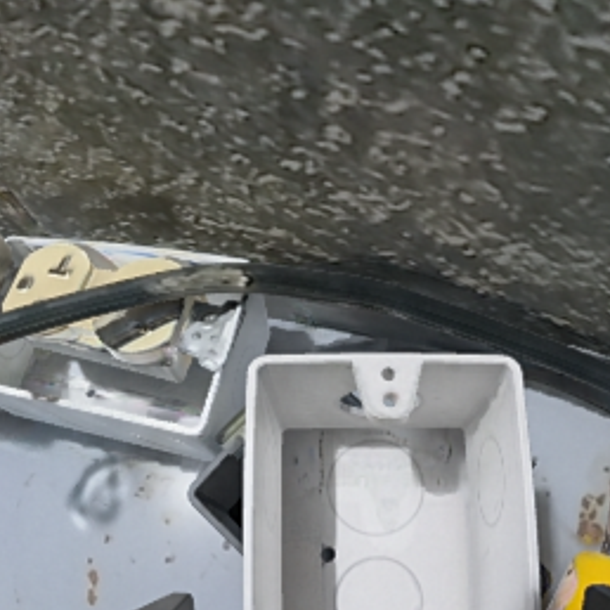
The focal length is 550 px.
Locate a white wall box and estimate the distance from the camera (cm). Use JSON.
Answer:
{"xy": [353, 485], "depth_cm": 14.5}

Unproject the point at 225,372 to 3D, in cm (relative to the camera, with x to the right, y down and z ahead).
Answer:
(-2.4, 2.0, 16.3)

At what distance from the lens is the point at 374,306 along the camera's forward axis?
18.1 cm

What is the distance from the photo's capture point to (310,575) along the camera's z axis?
13.3cm

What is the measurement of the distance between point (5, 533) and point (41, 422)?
0.049 meters

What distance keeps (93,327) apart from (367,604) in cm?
11.8

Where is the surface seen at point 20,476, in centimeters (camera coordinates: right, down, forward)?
(-12.0, 6.3, 19.9)

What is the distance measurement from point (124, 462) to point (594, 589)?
17.1 cm

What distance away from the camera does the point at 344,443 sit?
15.1cm

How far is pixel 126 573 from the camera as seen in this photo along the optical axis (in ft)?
0.582

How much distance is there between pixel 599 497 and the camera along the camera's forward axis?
178mm

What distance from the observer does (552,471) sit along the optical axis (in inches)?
7.26

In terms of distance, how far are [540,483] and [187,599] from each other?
0.473 ft

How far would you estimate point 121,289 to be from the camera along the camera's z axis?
0.497 ft

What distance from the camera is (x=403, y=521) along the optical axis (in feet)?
0.455
